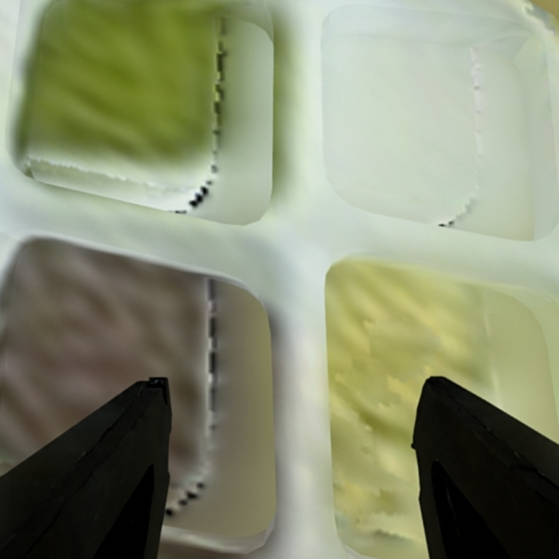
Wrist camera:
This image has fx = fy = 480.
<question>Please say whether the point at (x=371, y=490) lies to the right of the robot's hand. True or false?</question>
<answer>true</answer>
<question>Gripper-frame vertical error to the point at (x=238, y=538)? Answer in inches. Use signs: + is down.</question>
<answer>+1.8</answer>
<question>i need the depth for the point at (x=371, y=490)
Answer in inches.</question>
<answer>4.5</answer>
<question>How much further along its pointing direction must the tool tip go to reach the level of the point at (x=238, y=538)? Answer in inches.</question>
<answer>0.2</answer>
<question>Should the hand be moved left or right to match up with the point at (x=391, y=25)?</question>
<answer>right</answer>
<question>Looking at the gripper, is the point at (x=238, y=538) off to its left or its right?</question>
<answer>left</answer>
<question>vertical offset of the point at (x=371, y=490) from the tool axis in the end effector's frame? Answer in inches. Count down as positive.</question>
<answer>+1.5</answer>
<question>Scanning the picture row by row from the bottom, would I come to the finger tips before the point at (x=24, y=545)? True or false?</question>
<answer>false</answer>
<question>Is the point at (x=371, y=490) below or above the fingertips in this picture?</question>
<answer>below</answer>
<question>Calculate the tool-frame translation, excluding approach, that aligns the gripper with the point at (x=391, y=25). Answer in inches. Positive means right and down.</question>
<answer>(+1.1, -2.3)</answer>
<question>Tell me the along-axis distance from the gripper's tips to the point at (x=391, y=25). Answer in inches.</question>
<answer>3.6</answer>
